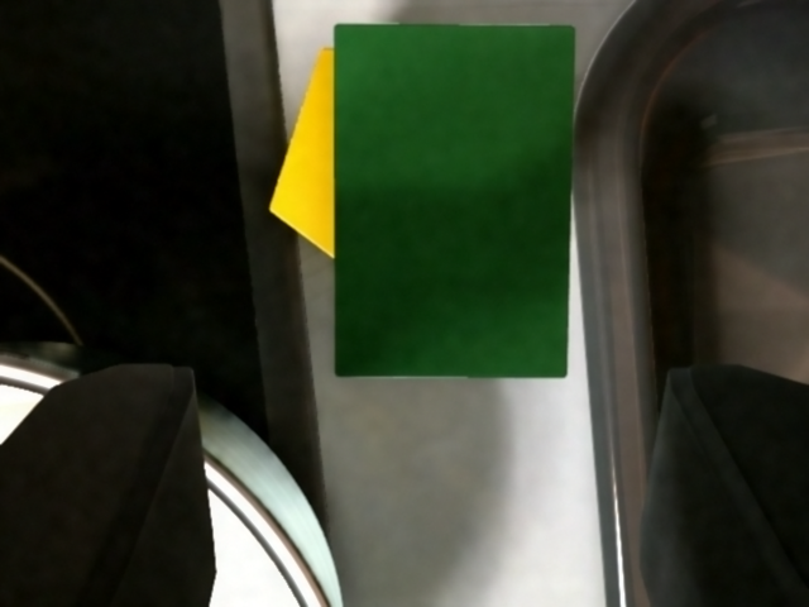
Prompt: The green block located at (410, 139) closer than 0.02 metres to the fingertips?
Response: No.

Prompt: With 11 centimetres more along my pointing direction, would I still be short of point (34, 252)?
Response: No.

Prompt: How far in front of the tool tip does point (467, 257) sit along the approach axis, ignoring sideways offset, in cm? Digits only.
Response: 1.9

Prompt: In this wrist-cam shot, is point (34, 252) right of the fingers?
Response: No.

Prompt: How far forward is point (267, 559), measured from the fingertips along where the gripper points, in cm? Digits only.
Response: 5.6

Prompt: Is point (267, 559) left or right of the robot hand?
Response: left

